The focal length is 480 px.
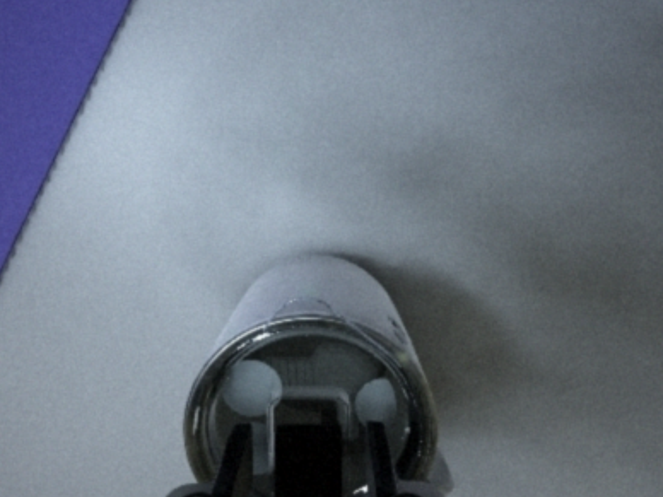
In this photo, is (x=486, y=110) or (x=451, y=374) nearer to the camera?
(x=486, y=110)

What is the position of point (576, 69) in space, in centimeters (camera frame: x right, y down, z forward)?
(11.9, -8.7, 23.3)

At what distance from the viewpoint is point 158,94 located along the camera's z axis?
234 millimetres

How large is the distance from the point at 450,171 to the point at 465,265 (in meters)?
0.050

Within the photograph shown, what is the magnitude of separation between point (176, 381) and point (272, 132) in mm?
145

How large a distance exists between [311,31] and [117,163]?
0.383 feet

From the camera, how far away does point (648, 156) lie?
9.55 inches

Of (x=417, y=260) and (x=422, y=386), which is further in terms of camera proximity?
(x=417, y=260)

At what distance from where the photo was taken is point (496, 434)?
0.908 feet

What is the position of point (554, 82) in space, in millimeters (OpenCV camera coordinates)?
(109, -81, 234)

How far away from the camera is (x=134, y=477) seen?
0.281 m

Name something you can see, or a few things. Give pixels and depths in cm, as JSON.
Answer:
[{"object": "white mug", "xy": [281, 280], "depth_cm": 20.5}]

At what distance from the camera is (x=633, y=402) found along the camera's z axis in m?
0.273

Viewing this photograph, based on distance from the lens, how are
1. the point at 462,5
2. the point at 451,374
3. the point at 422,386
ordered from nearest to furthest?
the point at 422,386 < the point at 462,5 < the point at 451,374

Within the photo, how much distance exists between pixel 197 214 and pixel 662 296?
248mm

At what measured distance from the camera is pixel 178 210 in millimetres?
247

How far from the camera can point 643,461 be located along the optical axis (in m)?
0.281

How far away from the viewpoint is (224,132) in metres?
0.238
